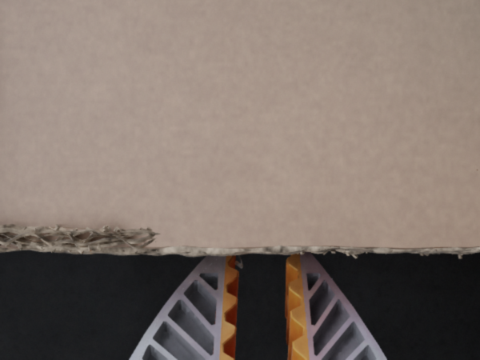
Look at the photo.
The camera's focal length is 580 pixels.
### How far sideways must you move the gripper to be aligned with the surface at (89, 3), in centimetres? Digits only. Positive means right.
-2.4

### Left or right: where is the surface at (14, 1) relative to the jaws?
left

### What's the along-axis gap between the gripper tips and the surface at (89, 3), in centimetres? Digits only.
0.9

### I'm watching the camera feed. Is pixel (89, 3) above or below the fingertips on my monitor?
above

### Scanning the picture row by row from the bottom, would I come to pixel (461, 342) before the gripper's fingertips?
yes

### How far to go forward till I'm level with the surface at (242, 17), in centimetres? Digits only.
0.7

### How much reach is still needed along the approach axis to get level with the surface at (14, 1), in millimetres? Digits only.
10

